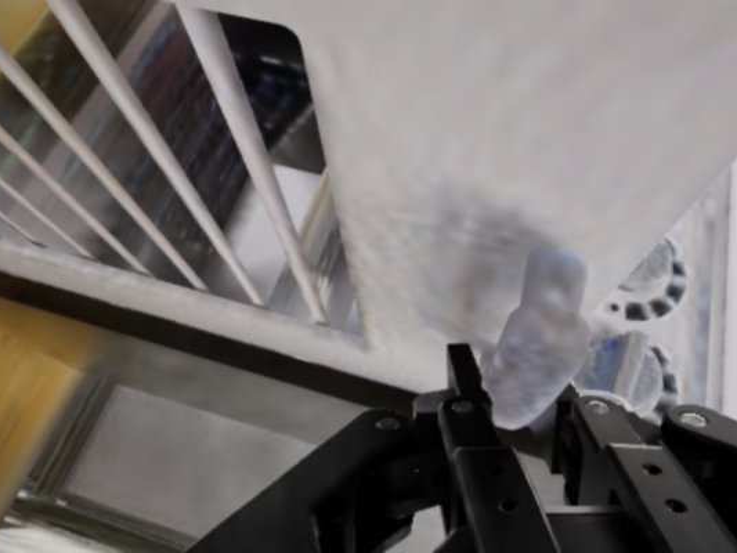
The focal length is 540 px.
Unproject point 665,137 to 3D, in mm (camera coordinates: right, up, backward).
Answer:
(46, 22, -82)

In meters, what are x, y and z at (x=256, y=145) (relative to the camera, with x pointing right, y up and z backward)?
(-0.028, 0.033, -0.135)

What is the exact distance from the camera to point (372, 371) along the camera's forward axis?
284 millimetres

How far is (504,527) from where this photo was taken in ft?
0.27

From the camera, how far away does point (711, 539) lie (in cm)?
7.8

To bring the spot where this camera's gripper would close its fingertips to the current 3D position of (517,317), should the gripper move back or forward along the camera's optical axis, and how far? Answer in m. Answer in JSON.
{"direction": "back", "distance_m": 0.057}

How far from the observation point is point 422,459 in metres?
0.12

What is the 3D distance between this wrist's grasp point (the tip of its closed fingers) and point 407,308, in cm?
3.6

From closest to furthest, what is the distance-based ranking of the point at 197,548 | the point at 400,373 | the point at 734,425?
1. the point at 197,548
2. the point at 734,425
3. the point at 400,373

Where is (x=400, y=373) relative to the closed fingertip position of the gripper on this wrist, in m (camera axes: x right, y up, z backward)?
(-0.024, -0.018, -0.101)

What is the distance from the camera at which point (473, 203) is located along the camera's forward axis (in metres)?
0.12

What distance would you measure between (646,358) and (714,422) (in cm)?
17.8

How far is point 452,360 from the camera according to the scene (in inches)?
6.07

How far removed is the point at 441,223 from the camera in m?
0.13

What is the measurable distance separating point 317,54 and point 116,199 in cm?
13.5

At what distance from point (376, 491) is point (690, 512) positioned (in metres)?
0.06

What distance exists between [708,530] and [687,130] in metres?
0.06

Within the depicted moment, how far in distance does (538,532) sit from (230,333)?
0.819ft

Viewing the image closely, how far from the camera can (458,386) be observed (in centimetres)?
14.0

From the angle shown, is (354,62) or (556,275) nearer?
(354,62)

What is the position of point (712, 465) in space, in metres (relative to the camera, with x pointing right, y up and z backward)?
(0.073, -0.040, -0.113)

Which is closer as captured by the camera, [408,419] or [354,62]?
[354,62]

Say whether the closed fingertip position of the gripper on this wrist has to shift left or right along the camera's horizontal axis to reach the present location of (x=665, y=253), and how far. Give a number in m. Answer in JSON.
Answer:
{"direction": "right", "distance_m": 0.129}

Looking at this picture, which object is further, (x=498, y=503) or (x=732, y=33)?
(x=498, y=503)

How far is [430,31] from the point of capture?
3.08 inches

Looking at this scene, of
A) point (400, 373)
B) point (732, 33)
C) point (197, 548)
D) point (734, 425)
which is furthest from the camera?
point (400, 373)

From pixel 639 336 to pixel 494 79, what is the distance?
231mm
